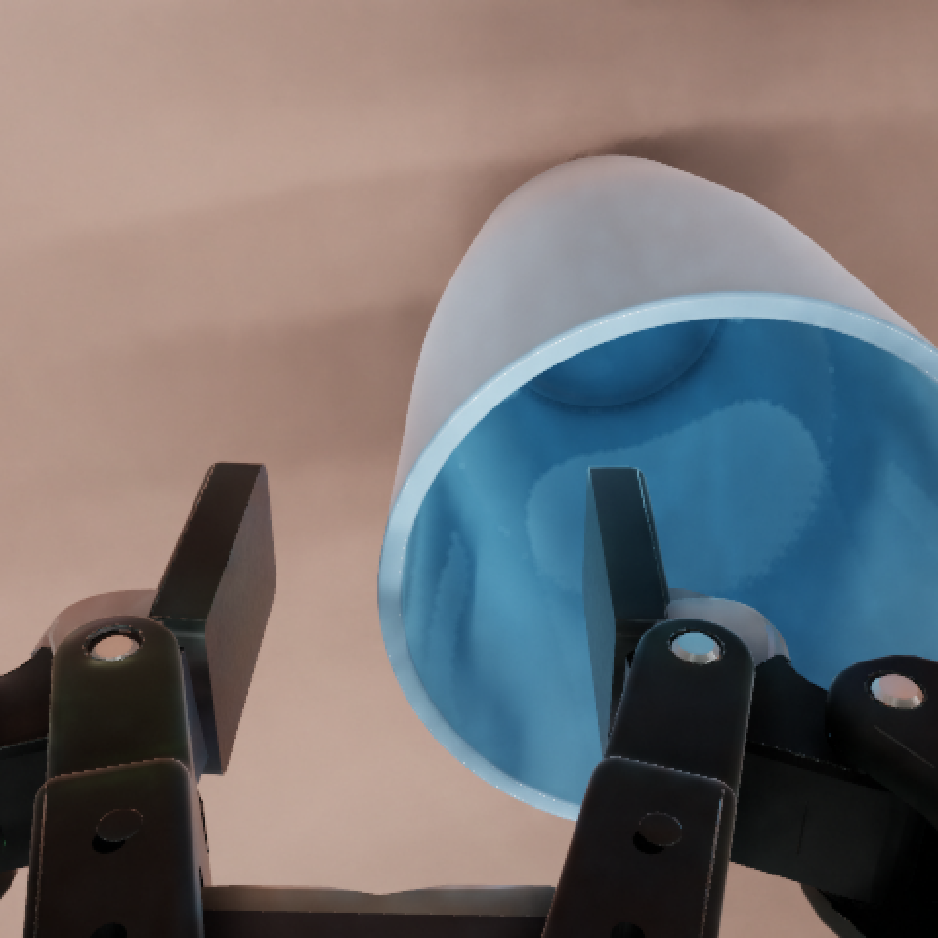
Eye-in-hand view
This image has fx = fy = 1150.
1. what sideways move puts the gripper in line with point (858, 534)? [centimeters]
6.4 right
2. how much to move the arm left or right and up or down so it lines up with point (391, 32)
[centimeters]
1.0 left / 5.3 up
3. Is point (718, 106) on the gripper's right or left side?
right
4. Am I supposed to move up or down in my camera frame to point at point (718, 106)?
up
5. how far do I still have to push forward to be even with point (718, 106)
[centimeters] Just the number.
8.3
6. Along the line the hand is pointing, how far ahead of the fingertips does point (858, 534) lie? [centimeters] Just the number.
1.2
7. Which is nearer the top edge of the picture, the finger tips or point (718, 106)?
point (718, 106)
